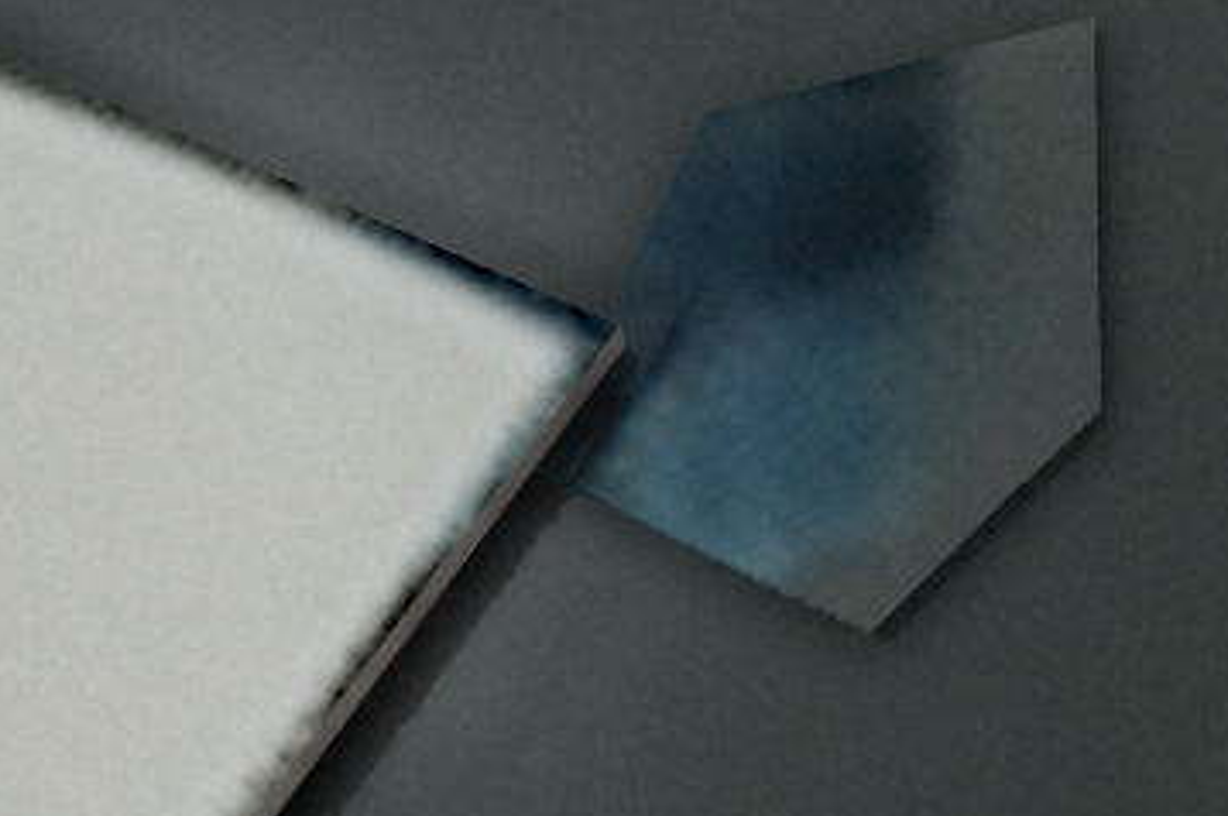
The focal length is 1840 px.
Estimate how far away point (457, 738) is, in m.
0.25
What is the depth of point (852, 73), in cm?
30.0
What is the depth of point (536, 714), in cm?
25.5
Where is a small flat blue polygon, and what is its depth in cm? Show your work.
Pixel: (859, 444)
Edges: (676, 175), (1101, 388)
Apparent size = sqrt((1101 - 676)**2 + (388 - 175)**2) = 475 px
Physical size ~ 7.4 cm
Distance from the camera = focal length * physical size / apparent size = 1840 * 7.4 / 475 = 28.7 cm
